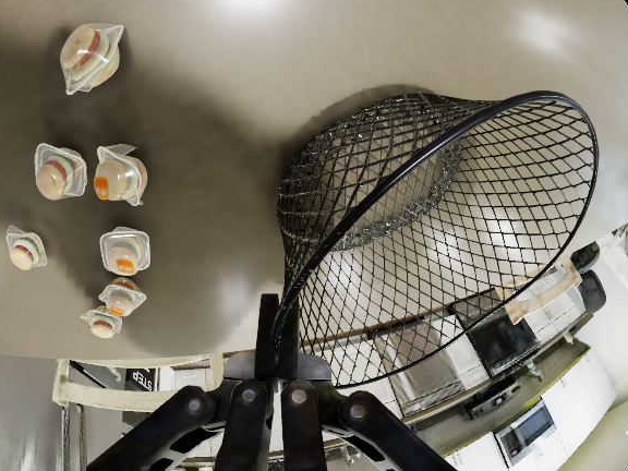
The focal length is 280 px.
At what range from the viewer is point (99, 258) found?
181 mm

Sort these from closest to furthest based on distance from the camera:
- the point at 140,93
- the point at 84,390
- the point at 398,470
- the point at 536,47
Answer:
the point at 398,470, the point at 140,93, the point at 536,47, the point at 84,390

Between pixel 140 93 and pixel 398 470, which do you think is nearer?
pixel 398 470

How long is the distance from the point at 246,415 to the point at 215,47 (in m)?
0.165

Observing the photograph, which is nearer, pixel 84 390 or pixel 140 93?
pixel 140 93

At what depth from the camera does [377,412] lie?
73 millimetres

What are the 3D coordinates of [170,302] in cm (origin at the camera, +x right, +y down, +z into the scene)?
(-13.7, 6.4, 23.5)

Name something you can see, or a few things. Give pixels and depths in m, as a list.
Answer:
- black mesh basket [483, 115]: 0.056 m
- wrapped snack [57, 172]: 0.105 m

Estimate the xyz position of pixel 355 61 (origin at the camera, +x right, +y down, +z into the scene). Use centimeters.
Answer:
(2.6, -10.2, 14.0)

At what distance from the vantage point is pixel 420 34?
0.438ft

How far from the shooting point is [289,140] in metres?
0.165

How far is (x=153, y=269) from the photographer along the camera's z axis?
204 mm

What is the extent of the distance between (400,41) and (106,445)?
1.413 metres

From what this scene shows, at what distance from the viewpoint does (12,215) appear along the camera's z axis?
127mm

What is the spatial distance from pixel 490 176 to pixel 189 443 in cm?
29.9

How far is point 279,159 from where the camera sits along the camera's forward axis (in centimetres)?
17.2

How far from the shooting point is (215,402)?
7.8 cm

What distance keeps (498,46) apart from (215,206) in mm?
247
